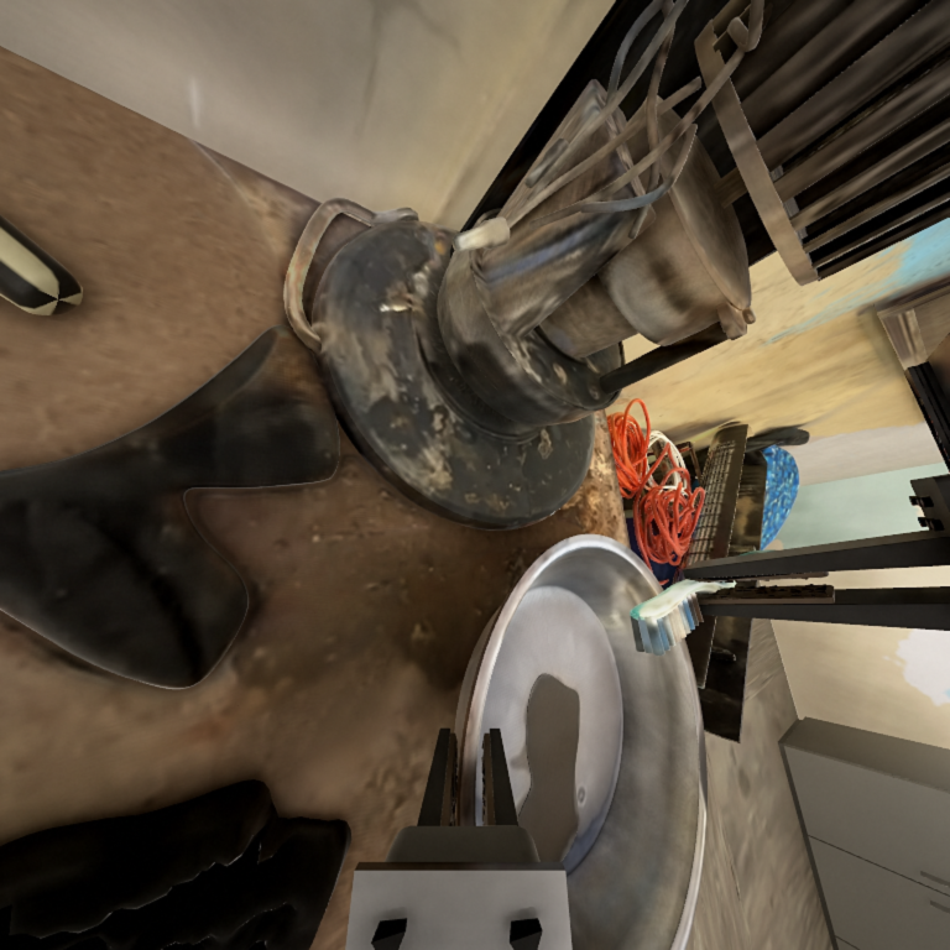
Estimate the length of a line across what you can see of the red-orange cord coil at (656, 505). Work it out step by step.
Real span ≈ 12.2 cm
Edge pixels: (634, 498), (697, 519)
Apparent span = √((697 − 634)² + (519 − 498)²) = 66 px
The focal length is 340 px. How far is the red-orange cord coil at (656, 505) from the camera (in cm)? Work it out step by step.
Depth = focal length × real span / apparent span = 340 × 12.2 / 66 = 62.8 cm
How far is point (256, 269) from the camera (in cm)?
18.6
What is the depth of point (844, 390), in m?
0.74
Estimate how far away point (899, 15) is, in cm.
7.8
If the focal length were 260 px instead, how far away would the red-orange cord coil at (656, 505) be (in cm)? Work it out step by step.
Depth = focal length × real span / apparent span = 260 × 12.2 / 66 = 48.1 cm
